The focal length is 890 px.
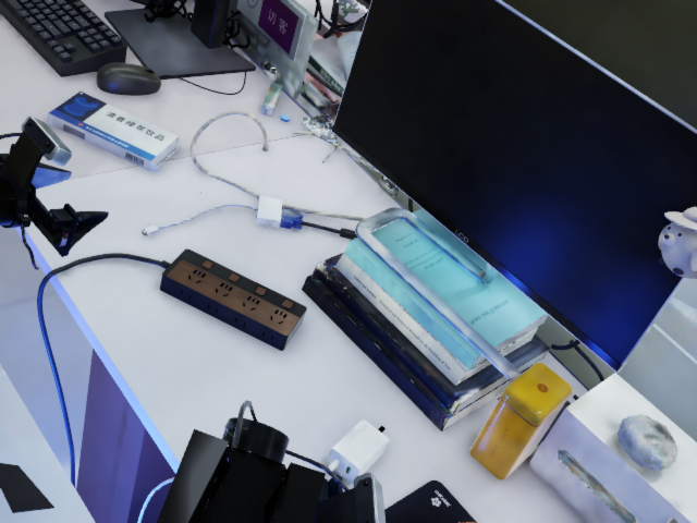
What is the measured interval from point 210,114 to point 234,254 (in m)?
0.360

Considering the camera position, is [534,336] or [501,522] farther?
[534,336]

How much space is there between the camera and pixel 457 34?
3.519 feet

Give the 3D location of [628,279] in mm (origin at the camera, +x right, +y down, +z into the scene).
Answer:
(318, 20, 1007)

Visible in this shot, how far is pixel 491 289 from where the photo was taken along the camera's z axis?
1.246m

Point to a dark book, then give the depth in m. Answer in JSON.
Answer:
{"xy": [344, 318], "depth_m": 1.230}

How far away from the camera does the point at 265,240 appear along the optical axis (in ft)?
4.395

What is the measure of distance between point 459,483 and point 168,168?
0.673 meters

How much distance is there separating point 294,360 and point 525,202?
364mm

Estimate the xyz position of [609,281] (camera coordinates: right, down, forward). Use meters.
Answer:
(0.302, 0.023, 1.027)

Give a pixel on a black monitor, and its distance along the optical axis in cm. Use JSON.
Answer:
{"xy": [564, 180], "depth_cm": 102.8}

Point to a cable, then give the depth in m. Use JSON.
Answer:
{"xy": [218, 116], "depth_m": 1.404}

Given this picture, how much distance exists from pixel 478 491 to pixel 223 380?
1.132 feet

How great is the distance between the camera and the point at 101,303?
1159 millimetres

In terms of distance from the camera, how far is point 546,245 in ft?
3.528

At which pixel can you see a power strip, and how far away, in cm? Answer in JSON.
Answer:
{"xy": [231, 292], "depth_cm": 119.4}

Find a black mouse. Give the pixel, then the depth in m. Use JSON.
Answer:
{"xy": [134, 83], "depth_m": 1.515}

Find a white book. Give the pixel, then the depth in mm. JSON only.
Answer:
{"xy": [447, 366], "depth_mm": 1160}

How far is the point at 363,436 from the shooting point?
3.507ft

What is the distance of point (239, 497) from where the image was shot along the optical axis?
0.537 metres

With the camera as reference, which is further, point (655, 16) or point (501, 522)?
point (655, 16)

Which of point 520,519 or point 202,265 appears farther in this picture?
point 202,265

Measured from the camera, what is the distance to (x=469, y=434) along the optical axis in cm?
116.0
